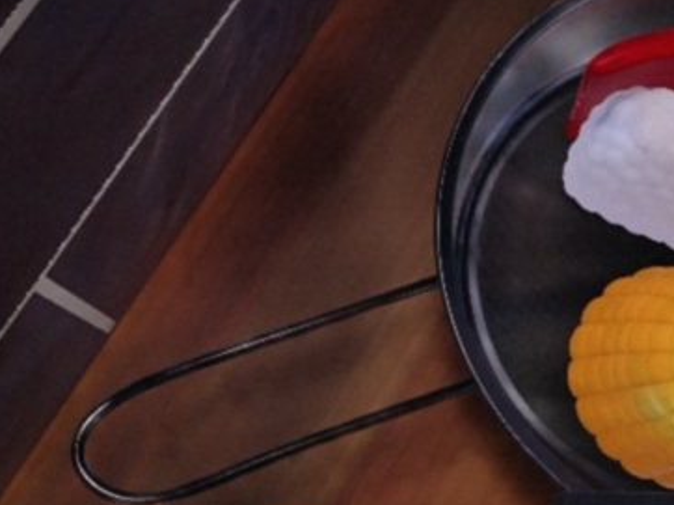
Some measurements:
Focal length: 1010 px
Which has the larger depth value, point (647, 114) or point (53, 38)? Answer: point (647, 114)
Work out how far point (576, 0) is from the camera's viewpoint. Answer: 163 millimeters
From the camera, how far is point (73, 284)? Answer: 149 millimeters
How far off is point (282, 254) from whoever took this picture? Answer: 185 millimeters
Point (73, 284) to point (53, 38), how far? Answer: 55 millimeters
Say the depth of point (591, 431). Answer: 173 millimeters
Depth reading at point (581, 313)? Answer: 180 millimeters
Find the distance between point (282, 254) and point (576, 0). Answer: 67 millimeters
